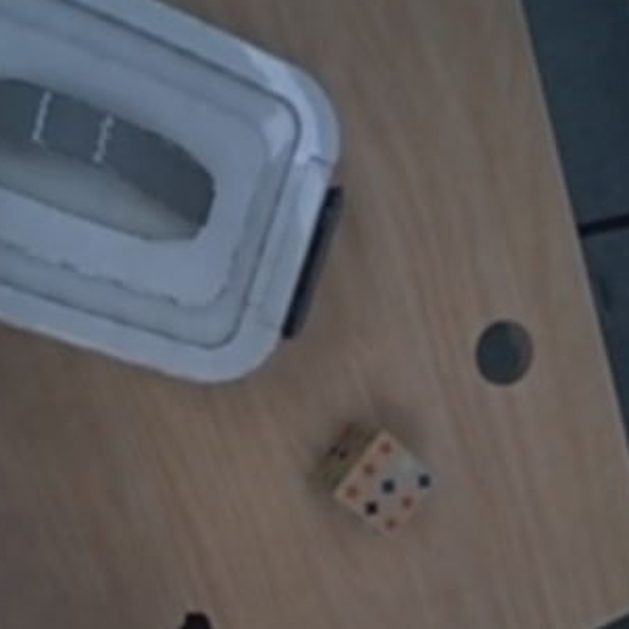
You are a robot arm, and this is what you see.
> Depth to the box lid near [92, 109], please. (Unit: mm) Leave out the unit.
350
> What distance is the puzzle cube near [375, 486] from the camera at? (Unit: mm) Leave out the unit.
511
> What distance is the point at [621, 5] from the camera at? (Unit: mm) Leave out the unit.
1376
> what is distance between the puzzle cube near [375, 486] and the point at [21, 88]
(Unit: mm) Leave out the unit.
319
